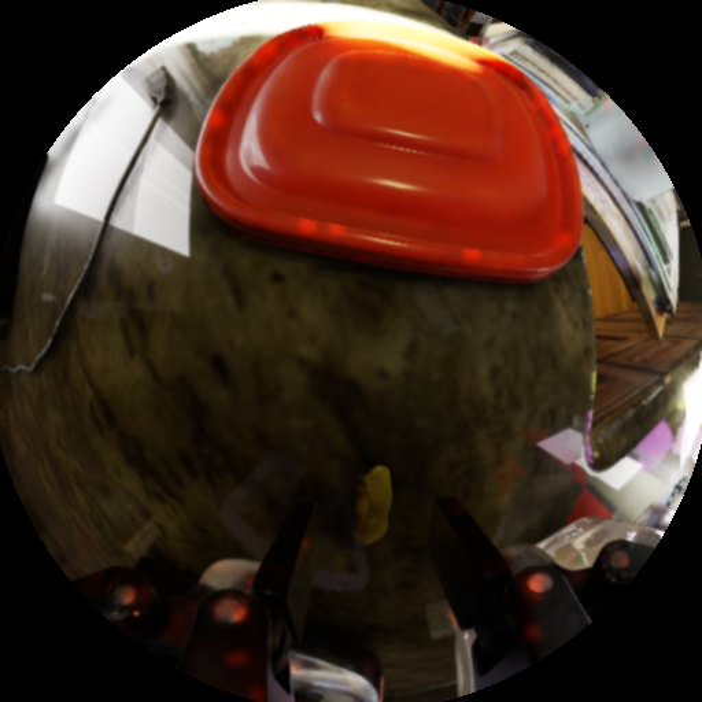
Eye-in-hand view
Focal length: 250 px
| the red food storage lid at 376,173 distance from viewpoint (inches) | 2.4 |
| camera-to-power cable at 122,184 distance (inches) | 2.4 |
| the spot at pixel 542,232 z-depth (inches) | 2.6 |
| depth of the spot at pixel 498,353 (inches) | 2.9 |
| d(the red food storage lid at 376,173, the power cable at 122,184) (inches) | 4.4 |
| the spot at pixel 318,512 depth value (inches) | 3.1 |
